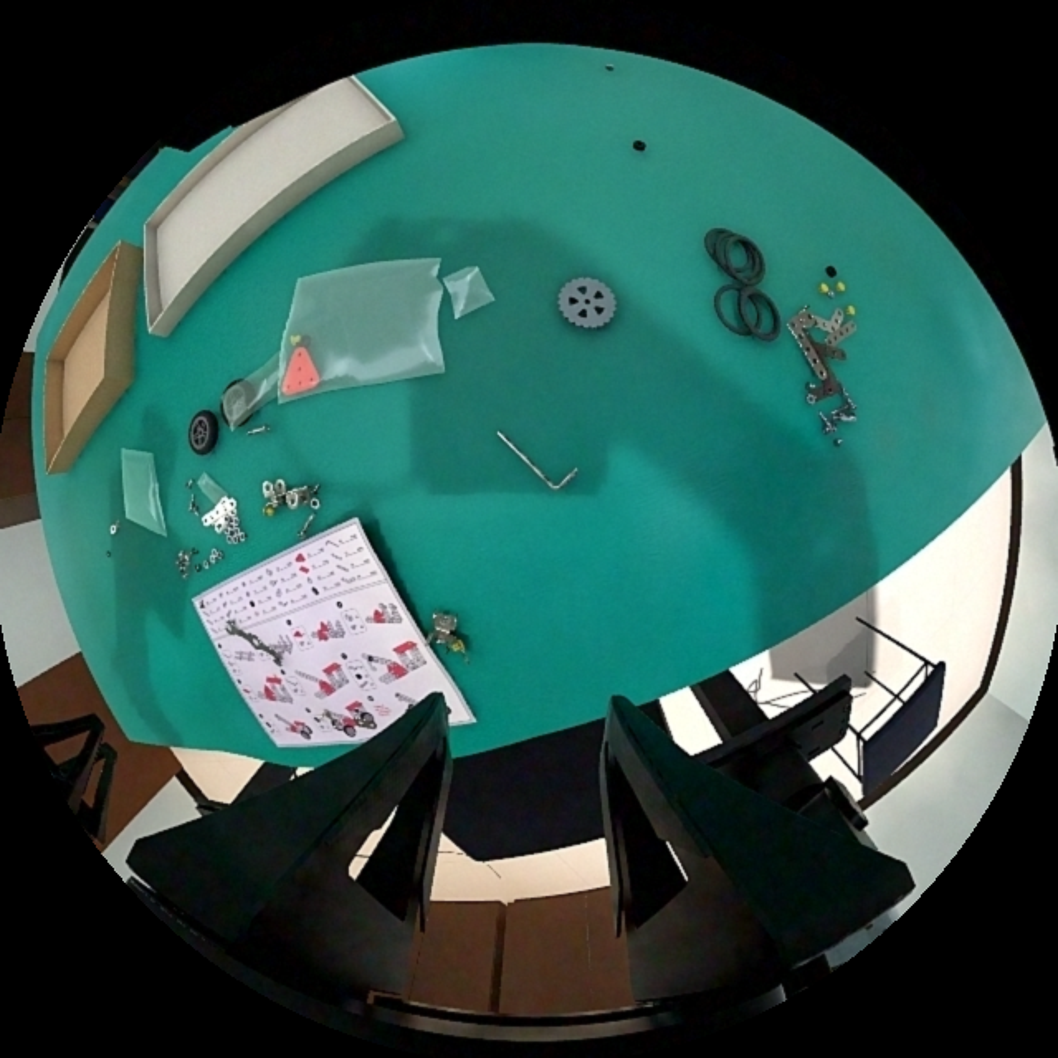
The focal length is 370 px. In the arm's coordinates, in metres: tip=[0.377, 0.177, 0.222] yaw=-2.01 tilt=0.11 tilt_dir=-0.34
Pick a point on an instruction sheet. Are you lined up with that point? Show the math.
Instruction sheet: at (308, 609)
Spot straight below the gripper: (532, 567)
Offset right in the picture ≈ -0.162 m
Offset up in the picture ≈ -0.038 m
Picture right, in the arm's axes = (cos(yaw), sin(yaw)) = (cos(-2.01), sin(-2.01)) = (-0.425, -0.905)
Picture up, in the arm's axes = (-sin(yaw), cos(yaw)) = (0.905, -0.425)
Move = offset right · picture right + offset up · picture up = -0.162 · (-0.425, -0.905) + (-0.038) · (0.905, -0.425) = (0.034, 0.163) m
New position = tip + move = (0.377, 0.177) + (0.034, 0.163) = (0.411, 0.340) m
Length of the move = √(0.034² + 0.163²) = 0.167 m
Lined up (within 0.02 m)? 0.167 ≥ 0.02, so no
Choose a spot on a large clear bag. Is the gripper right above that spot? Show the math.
Large clear bag: at (364, 331)
Spot straight below the gripper: (532, 567)
Offset right in the picture ≈ -0.106 m
Offset up in the picture ≈ 0.149 m
Picture right, in the arm's axes = (cos(yaw), sin(yaw)) = (cos(-2.01), sin(-2.01)) = (-0.425, -0.905)
Picture up, in the arm's axes = (-sin(yaw), cos(yaw)) = (0.905, -0.425)
Move = offset right · picture right + offset up · picture up = -0.106 · (-0.425, -0.905) + 0.149 · (0.905, -0.425) = (0.180, 0.033) m
New position = tip + move = (0.377, 0.177) + (0.180, 0.033) = (0.557, 0.210) m
Length of the move = √(0.180² + 0.033²) = 0.183 m
Lined up (within 0.02 m)? 0.183 ≥ 0.02, so no
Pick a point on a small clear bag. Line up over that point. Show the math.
Small clear bag: at (462, 281)
Spot straight below the gripper: (532, 567)
Offset right in the picture ≈ -0.043 m
Offset up in the picture ≈ 0.176 m
Picture right, in the arm's axes = (cos(yaw), sin(yaw)) = (cos(-2.01), sin(-2.01)) = (-0.425, -0.905)
Picture up, in the arm's axes = (-sin(yaw), cos(yaw)) = (0.905, -0.425)
Move = offset right · picture right + offset up · picture up = -0.043 · (-0.425, -0.905) + 0.176 · (0.905, -0.425) = (0.178, -0.036) m
New position = tip + move = (0.377, 0.177) + (0.178, -0.036) = (0.555, 0.141) m
Length of the move = √(0.178² + (-0.036)²) = 0.182 m
Lined up before moving (within 0.02 m)? 0.182 ≥ 0.02, so no
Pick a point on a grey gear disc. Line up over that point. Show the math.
Grey gear disc: at (574, 313)
Spot straight below the gripper: (532, 567)
Offset right in the picture ≈ 0.024 m
Offset up in the picture ≈ 0.153 m
Picture right, in the arm's axes = (cos(yaw), sin(yaw)) = (cos(-2.01), sin(-2.01)) = (-0.425, -0.905)
Picture up, in the arm's axes = (-sin(yaw), cos(yaw)) = (0.905, -0.425)
Move = offset right · picture right + offset up · picture up = 0.024 · (-0.425, -0.905) + 0.153 · (0.905, -0.425) = (0.128, -0.087) m
New position = tip + move = (0.377, 0.177) + (0.128, -0.087) = (0.505, 0.090) m
Length of the move = √(0.128² + (-0.087)²) = 0.155 m
Lined up before moving (within 0.02 m)? 0.155 ≥ 0.02, so no
